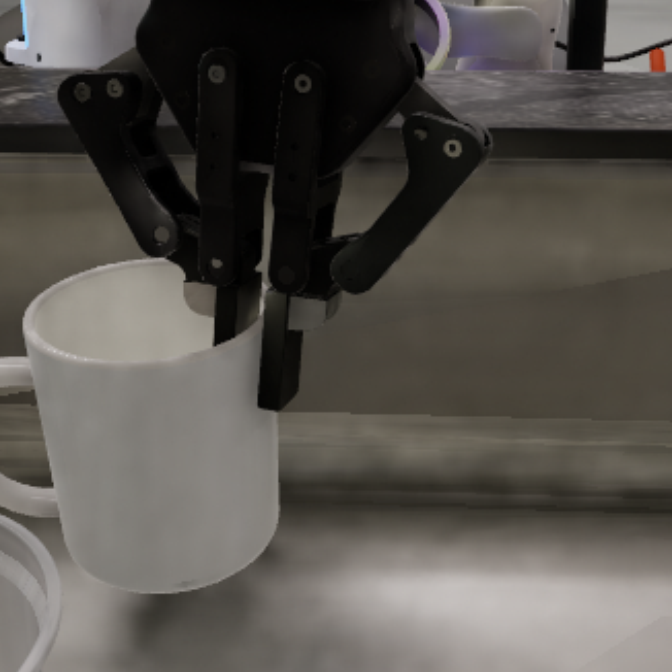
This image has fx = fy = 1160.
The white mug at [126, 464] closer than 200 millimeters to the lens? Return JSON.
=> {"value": false}
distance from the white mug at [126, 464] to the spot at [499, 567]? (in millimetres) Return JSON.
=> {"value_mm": 148}
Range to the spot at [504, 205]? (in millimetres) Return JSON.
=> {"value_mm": 429}
